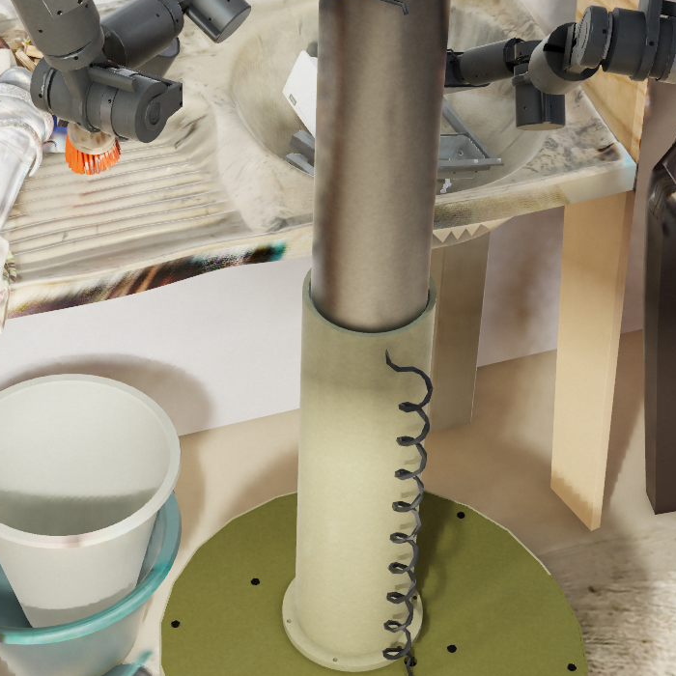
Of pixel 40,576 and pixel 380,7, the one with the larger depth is pixel 40,576.
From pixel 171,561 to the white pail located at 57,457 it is 28 centimetres.
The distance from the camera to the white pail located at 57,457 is 326 centimetres.
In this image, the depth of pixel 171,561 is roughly 311 centimetres.
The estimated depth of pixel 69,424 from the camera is 324 centimetres.
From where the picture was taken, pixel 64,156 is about 283 centimetres away.
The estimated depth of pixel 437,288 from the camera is 339 centimetres.
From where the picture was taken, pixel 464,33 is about 300 centimetres away.
